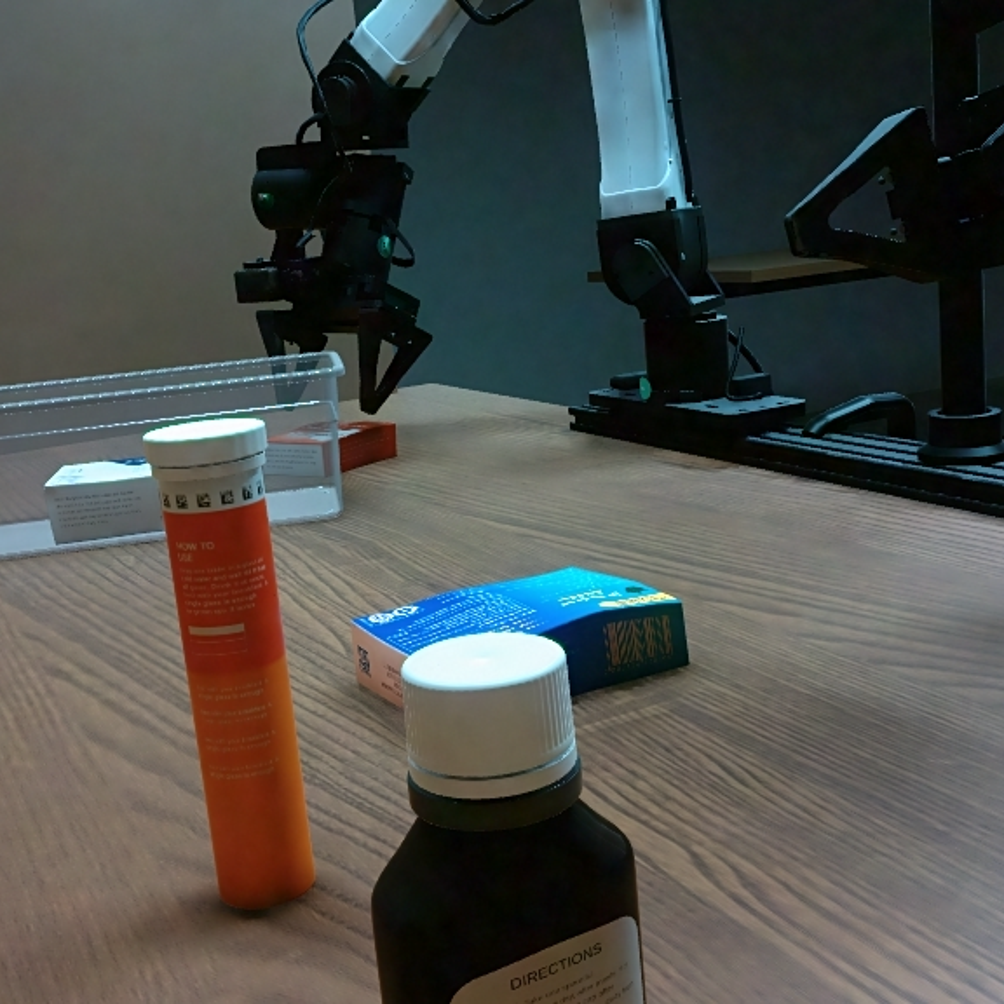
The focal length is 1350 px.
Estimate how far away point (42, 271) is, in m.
1.32
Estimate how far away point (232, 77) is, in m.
1.38
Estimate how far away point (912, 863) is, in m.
0.38
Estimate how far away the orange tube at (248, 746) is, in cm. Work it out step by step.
True size ~ 12.4 cm
Edges: (210, 479), (271, 907)
Size in the image = sqrt((271 - 210)**2 + (907 - 479)**2) = 432 px
Distance = focal length * true size / size in the image = 1350 * 12.4 / 432 = 38.8 cm
